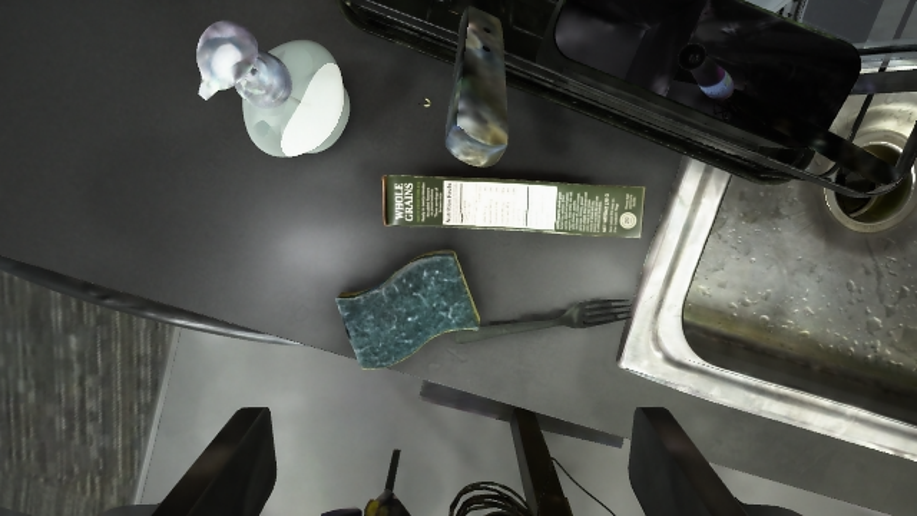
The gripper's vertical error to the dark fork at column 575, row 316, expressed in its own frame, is 81 millimetres down.
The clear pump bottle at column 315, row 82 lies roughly 255 millimetres from the fingertips.
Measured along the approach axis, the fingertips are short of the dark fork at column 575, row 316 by 271 millimetres.
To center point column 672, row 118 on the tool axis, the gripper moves 126 millimetres right and 84 millimetres up.
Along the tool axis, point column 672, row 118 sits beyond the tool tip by 168 millimetres.
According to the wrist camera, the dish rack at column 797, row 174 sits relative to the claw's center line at 52 millimetres up.
